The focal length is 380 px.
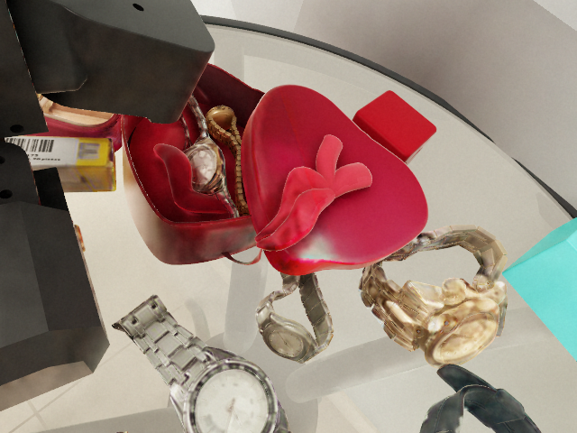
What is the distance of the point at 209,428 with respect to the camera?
0.558 feet

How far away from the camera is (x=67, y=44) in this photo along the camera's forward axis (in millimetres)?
94

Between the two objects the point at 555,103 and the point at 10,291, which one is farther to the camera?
the point at 555,103

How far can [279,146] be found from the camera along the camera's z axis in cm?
21.7

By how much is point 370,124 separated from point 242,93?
9.6 cm

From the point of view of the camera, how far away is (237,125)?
285 mm

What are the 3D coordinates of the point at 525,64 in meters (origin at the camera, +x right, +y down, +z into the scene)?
(0.209, -0.134, 0.332)

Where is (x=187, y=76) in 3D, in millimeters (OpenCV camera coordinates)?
(-32, -45, 120)

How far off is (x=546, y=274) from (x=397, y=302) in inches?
4.87

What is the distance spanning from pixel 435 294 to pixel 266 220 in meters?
0.107

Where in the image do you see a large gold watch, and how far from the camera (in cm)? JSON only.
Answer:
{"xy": [445, 310], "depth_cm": 20.9}

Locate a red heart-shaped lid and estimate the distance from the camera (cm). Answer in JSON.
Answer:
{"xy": [367, 214], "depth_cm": 22.5}

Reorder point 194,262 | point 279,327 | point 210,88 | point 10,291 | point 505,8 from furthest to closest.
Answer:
1. point 505,8
2. point 210,88
3. point 194,262
4. point 279,327
5. point 10,291

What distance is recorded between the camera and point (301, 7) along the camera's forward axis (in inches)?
18.02

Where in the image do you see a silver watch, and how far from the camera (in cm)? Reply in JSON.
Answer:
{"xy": [215, 400], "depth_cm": 17.6}

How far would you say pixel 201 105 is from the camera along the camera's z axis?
0.283 meters

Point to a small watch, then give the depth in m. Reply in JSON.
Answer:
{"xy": [287, 344], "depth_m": 0.206}

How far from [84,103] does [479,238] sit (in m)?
0.269

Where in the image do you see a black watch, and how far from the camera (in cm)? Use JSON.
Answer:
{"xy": [502, 405], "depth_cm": 20.9}

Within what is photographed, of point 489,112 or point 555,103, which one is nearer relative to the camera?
point 555,103

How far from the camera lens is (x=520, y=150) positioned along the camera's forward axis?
0.369 m

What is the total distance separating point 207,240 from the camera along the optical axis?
0.209m
